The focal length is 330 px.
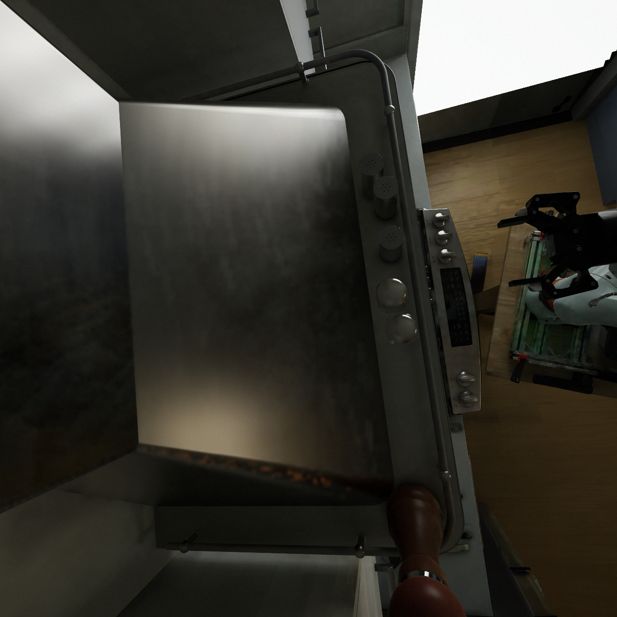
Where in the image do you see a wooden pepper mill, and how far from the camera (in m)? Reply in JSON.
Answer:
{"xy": [411, 542], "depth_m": 0.371}

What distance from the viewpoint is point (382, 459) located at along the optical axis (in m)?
0.463

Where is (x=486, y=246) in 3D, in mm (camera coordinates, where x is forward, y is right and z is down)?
(2052, 1102, -387)

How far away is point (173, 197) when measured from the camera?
0.922 feet

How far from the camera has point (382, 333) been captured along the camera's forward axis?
1.636 feet

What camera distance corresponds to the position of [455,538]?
45.5 centimetres

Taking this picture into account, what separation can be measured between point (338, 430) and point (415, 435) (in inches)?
5.76

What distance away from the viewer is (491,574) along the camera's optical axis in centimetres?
132.2

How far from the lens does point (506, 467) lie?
1.937 metres

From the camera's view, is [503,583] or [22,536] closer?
[22,536]

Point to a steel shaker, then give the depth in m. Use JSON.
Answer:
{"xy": [387, 186], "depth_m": 0.434}

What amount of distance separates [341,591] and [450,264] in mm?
1067

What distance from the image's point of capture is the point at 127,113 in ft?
0.860

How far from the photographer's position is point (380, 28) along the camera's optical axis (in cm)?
125.3

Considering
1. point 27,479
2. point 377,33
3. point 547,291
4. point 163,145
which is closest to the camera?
point 27,479

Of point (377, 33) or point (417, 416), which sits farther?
point (377, 33)

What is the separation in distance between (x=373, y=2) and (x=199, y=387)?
1.466 metres

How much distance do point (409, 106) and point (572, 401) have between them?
1.824 m

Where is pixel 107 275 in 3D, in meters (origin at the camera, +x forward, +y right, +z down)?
(0.224, -0.136, -0.022)

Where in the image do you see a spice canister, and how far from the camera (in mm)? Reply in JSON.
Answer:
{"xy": [391, 240], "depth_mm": 427}
